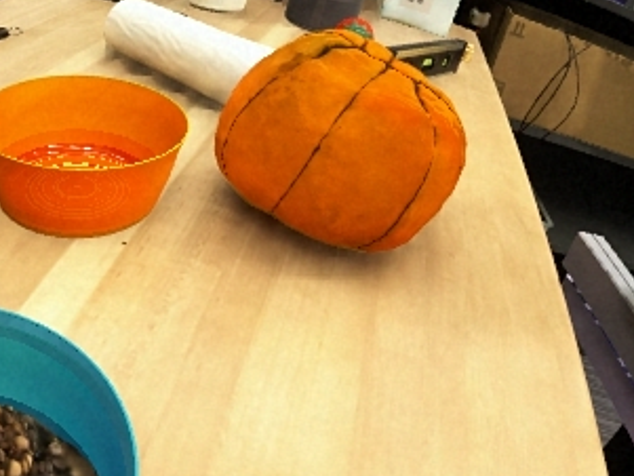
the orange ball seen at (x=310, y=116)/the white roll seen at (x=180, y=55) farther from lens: The white roll
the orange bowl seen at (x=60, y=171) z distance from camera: 0.27 m
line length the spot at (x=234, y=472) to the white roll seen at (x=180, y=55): 0.35 m
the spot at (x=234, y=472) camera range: 0.22 m
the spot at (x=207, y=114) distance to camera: 0.47 m
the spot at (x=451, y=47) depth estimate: 0.70 m
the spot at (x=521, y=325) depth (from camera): 0.34 m
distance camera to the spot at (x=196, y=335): 0.27 m
